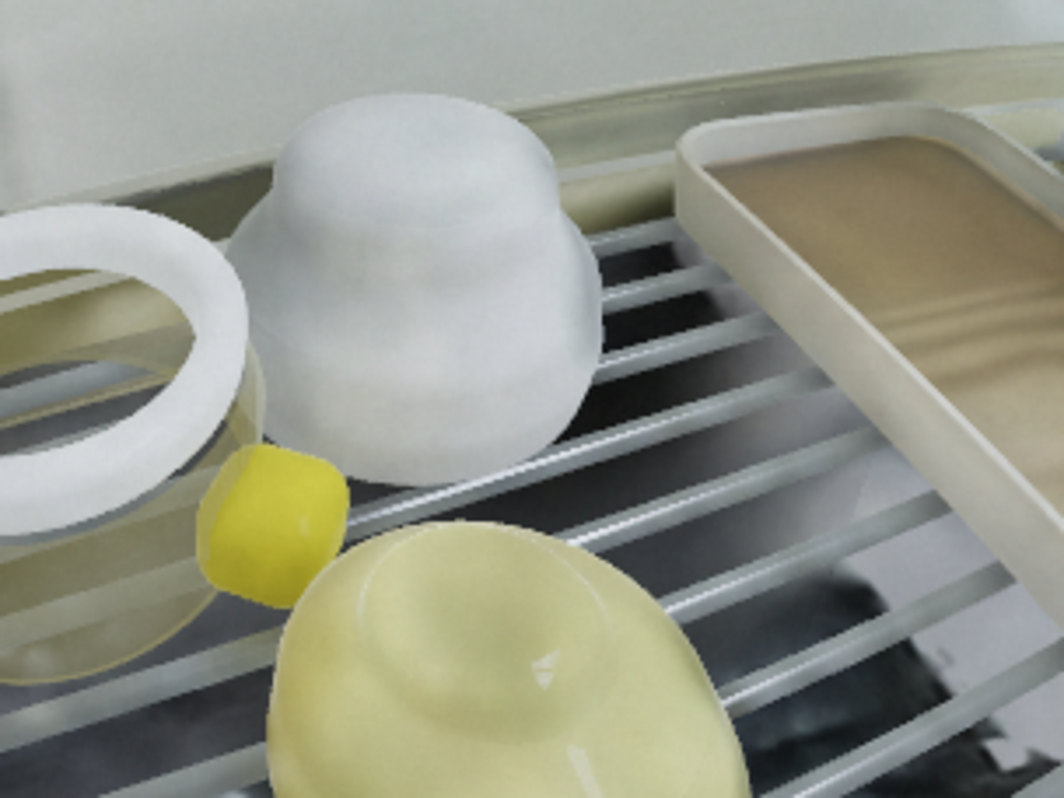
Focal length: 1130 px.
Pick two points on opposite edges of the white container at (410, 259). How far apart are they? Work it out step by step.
True span ≈ 7.2 cm
Endpoints: (374, 94), (460, 482)
Span in pixels = √((460 - 374)² + (482 - 94)²) = 397 px
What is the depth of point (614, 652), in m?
0.126
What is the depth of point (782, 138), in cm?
27.4
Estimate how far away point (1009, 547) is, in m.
0.190
